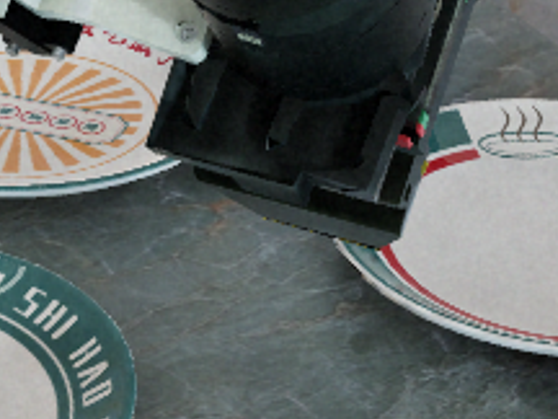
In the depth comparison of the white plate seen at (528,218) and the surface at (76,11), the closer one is the surface at (76,11).
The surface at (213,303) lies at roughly 0.627 metres from the camera.
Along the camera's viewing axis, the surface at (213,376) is 0.590 metres out.
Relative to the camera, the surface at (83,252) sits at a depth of 0.654 metres.
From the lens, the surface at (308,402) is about 0.579 metres away.
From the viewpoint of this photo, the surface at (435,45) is 0.437 metres away.
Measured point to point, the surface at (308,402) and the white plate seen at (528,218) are 0.137 metres apart.
